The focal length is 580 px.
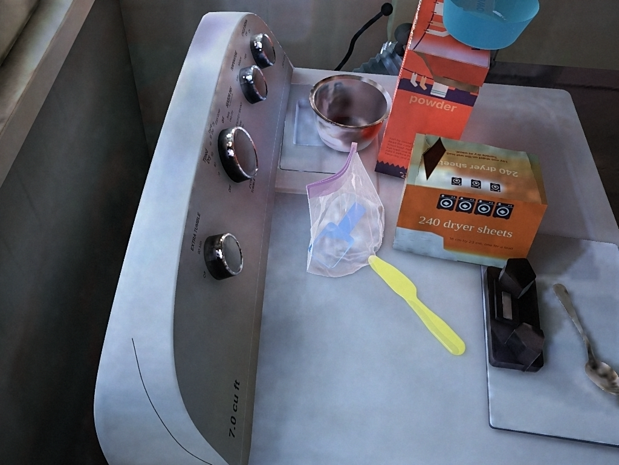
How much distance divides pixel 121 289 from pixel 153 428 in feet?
0.439

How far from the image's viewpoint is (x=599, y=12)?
111.3 centimetres

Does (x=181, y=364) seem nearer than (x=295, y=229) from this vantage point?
Yes

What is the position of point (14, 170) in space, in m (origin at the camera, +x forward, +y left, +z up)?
(0.744, 0.378, 0.079)

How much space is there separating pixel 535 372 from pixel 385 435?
20.2 cm

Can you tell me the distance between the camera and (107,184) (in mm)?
1120

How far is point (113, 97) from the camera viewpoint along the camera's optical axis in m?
1.118

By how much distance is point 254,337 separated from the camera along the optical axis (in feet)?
2.279

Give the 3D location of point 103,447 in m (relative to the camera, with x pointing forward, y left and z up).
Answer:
(0.563, 0.200, -0.208)

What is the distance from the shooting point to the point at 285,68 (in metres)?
0.992

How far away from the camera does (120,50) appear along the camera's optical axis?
1141mm

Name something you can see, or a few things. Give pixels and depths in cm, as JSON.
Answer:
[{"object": "silver metal bowl", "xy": [345, 96], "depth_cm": 94.4}, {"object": "clear plastic bag", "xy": [356, 230], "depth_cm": 73.0}, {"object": "black holder", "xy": [520, 313], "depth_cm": 72.7}, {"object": "yellow plastic utensil", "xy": [434, 321], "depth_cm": 72.9}, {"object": "dryer knob", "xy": [254, 77], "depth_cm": 81.3}]

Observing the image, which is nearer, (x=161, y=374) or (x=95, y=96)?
(x=161, y=374)

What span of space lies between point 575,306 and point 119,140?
0.892 meters

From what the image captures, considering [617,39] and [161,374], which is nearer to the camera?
[161,374]

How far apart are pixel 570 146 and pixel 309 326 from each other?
55.3 centimetres

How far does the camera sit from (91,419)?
1.130m

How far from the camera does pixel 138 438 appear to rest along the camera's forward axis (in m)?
0.547
